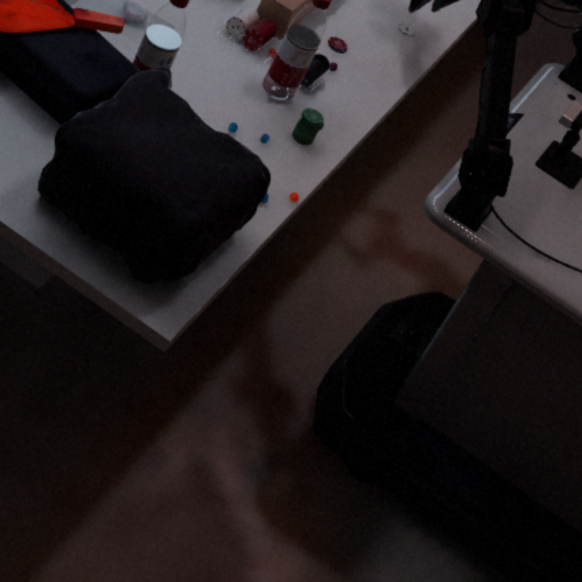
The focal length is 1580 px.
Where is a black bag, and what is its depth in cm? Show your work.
Pixel: (167, 193)
Opposite edges: (82, 110), (219, 245)
Size in pixels = sqrt((219 - 82)^2 + (245 - 110)^2) = 192 px
Physical size: about 28.8 cm
Depth = focal length * physical size / size in pixels = 1580 * 28.8 / 192 = 237.0 cm
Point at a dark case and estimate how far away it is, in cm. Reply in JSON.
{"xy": [30, 84], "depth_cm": 256.5}
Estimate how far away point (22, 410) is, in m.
3.066
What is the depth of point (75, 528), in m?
2.907
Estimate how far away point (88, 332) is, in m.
3.279
